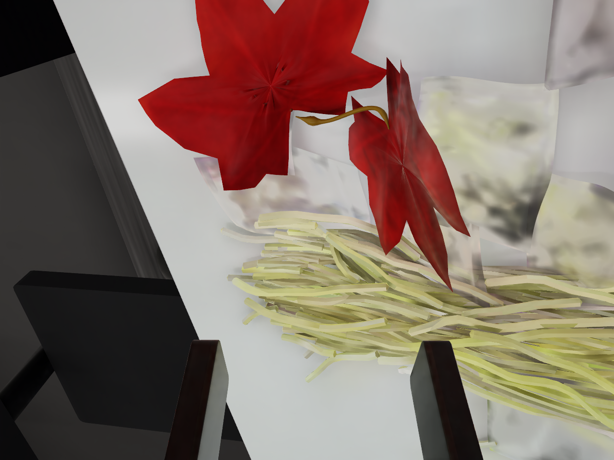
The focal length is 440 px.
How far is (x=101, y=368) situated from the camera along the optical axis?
3.044ft

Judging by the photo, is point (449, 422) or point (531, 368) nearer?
point (449, 422)

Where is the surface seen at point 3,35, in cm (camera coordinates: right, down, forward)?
(-47.1, -30.2, 68.4)

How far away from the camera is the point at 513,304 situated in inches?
10.73

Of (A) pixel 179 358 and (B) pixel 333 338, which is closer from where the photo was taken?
(B) pixel 333 338

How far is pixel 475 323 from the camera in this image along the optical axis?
273 mm

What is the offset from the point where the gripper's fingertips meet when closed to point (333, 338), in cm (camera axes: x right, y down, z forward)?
(1.6, 5.0, 21.7)

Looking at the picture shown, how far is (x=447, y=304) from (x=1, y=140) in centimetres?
133.7

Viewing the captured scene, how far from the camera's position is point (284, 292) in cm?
30.1

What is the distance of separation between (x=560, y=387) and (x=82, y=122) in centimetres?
119.6

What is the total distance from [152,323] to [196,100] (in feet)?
2.219

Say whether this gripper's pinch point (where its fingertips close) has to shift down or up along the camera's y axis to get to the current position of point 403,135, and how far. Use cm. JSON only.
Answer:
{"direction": "up", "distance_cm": 7.6}

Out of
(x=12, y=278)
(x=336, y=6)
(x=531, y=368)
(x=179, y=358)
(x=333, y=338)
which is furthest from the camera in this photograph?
(x=12, y=278)

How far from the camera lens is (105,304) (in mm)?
821

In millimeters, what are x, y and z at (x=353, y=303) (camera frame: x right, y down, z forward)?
(32, 51, 308)

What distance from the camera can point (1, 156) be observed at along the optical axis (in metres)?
1.237

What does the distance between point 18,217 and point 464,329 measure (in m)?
1.443

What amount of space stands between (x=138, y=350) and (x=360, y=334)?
0.713 metres

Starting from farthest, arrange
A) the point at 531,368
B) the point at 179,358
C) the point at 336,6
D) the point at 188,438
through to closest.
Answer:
the point at 179,358 → the point at 531,368 → the point at 336,6 → the point at 188,438

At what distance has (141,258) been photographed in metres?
1.361

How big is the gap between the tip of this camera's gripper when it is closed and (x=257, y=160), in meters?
0.163

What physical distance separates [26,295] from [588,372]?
2.987ft

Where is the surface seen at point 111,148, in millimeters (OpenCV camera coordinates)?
(-518, -216, 1169)

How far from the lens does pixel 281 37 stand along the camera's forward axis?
0.230 meters

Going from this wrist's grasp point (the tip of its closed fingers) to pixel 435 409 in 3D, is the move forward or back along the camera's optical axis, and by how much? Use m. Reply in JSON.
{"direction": "back", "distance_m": 0.019}

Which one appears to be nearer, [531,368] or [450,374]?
[450,374]

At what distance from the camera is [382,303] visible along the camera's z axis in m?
0.287
